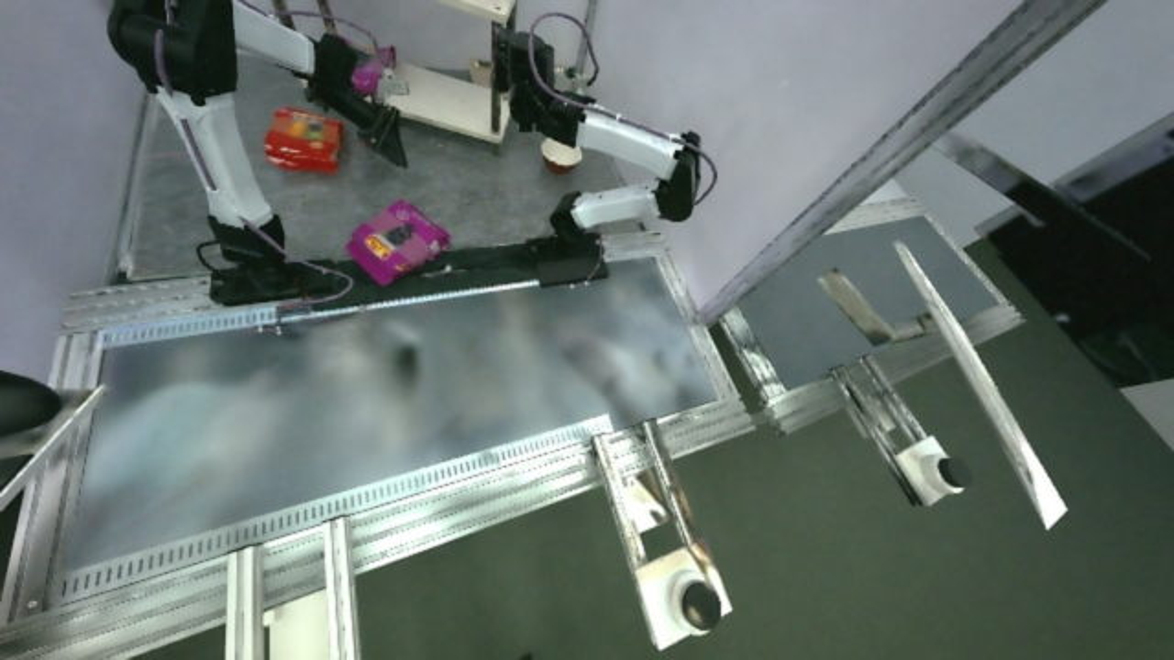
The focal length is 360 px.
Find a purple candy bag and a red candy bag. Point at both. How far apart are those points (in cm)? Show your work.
Purple candy bag: at (376, 250), depth: about 76.9 cm
Red candy bag: at (307, 136), depth: about 85.2 cm
Offset in the image plane: about 35.6 cm
Depth offset = 85.2 - 76.9 = 8.3 cm
Total distance = sqrt(offset in the image plane^2 + depth offset^2) = sqrt(35.6^2 + 8.3^2) = 36.6 cm
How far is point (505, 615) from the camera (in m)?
1.20
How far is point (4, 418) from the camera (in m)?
0.29
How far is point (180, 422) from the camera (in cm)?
60.0
